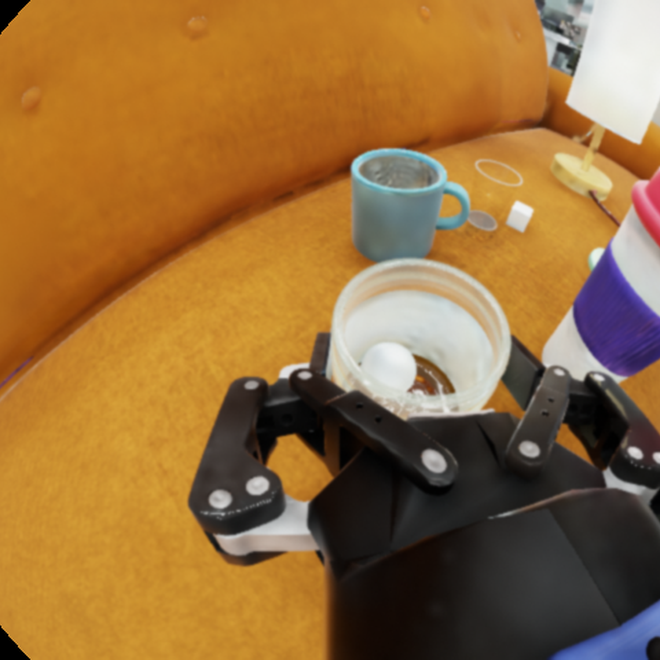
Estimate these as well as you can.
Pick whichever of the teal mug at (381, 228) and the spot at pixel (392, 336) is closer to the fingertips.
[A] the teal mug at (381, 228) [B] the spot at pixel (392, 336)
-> B
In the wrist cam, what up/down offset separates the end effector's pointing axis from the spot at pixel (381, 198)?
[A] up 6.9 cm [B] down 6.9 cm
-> A
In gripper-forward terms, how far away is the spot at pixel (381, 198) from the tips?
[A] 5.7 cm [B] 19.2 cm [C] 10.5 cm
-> C
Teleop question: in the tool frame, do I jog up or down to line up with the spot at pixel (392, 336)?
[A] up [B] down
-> B
